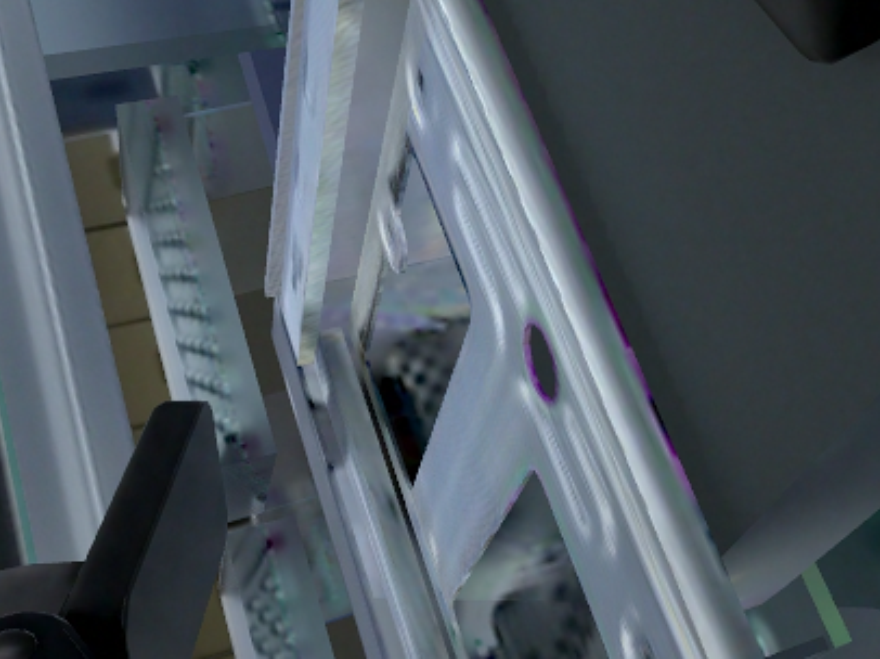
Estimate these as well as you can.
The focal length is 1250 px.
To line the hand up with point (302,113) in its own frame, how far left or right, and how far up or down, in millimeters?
left by 46 and up by 11

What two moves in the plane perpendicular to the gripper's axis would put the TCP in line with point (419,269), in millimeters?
left by 33 and down by 53

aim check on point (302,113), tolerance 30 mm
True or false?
false

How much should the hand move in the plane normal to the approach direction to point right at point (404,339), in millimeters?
left by 36 and down by 62

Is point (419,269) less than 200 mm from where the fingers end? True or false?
true

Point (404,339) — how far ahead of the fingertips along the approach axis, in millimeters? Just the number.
117

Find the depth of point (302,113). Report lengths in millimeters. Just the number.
224

